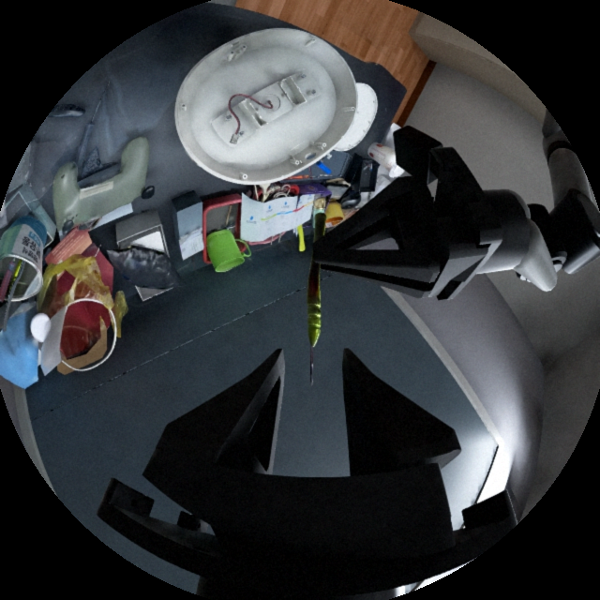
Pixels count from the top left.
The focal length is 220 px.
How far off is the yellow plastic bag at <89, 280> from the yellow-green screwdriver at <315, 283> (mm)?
351 millimeters.
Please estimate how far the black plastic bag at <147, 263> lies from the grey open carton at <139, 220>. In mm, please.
90 millimeters.
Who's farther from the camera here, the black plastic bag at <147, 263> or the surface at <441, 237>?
The black plastic bag at <147, 263>.
